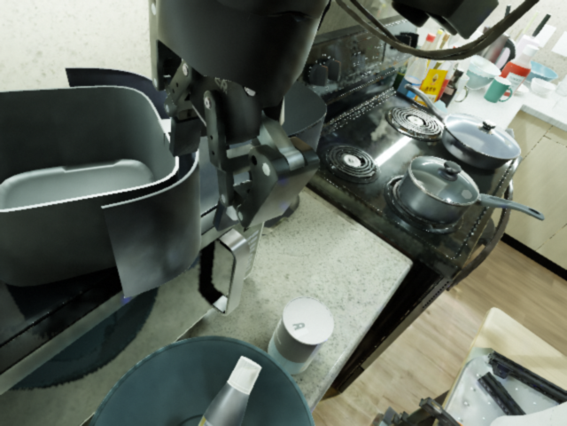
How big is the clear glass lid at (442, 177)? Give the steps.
Physical span ≈ 19.3 cm
Opposite edges: (410, 162), (479, 196)
Span in pixels = √((479 − 410)² + (196 − 162)²) = 77 px
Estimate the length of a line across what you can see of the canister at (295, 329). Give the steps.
Physical span ≈ 8.1 cm
Opposite edges: (280, 318), (320, 348)
Span in pixels = √((320 − 280)² + (348 − 318)²) = 50 px
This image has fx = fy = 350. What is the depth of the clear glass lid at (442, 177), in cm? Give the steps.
Distance from the camera = focal length × physical span / span in pixels = 350 × 19.3 / 77 = 87.7 cm
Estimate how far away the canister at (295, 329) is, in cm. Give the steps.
Distance from the camera = focal length × physical span / span in pixels = 350 × 8.1 / 50 = 56.7 cm
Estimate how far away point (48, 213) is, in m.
0.31
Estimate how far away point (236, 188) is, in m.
0.21
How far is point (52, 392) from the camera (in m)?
0.39
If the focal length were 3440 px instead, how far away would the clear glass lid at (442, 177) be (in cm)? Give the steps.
Distance from the camera = focal length × physical span / span in pixels = 3440 × 19.3 / 77 = 862.2 cm
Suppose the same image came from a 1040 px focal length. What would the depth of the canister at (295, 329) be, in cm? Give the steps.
Distance from the camera = focal length × physical span / span in pixels = 1040 × 8.1 / 50 = 168.5 cm
